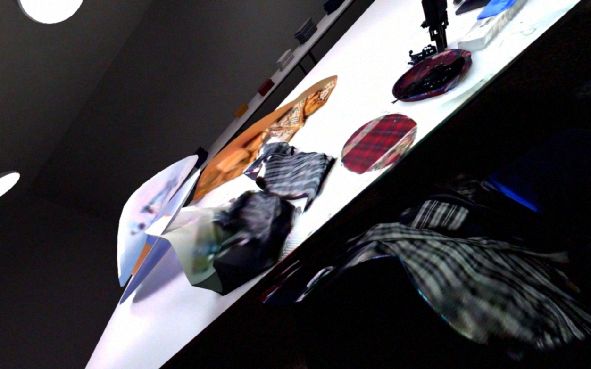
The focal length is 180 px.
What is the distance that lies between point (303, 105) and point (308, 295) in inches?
49.69

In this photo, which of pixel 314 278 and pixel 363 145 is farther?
pixel 363 145

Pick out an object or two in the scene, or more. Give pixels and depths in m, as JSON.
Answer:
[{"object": "grey striped cloth", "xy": [304, 175], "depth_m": 0.907}, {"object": "orange cloth", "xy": [295, 113], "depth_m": 1.402}, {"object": "plaid clothes", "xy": [528, 274], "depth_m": 0.478}, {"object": "pale green cloth", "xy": [194, 248], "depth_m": 0.858}]

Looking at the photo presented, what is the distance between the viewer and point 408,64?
34.50 inches

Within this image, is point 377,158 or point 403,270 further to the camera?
point 377,158

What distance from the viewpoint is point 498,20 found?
635mm

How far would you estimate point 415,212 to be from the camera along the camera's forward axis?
68.8 cm

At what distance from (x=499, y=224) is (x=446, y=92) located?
0.489 m

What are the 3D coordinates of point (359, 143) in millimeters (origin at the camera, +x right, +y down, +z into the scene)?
(290, -185, 816)

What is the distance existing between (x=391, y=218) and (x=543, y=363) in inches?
18.07

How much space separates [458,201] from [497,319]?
1.195ft

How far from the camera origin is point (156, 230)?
1062mm

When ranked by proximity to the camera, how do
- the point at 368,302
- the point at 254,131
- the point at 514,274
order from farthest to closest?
the point at 254,131 > the point at 368,302 > the point at 514,274

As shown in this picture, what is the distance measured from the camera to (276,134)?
1501 mm

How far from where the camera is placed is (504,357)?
398 mm

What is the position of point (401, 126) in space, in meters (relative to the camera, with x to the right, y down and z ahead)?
(0.419, -0.232, 0.714)

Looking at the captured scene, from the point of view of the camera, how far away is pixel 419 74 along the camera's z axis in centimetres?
80.5

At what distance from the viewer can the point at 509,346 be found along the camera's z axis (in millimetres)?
399
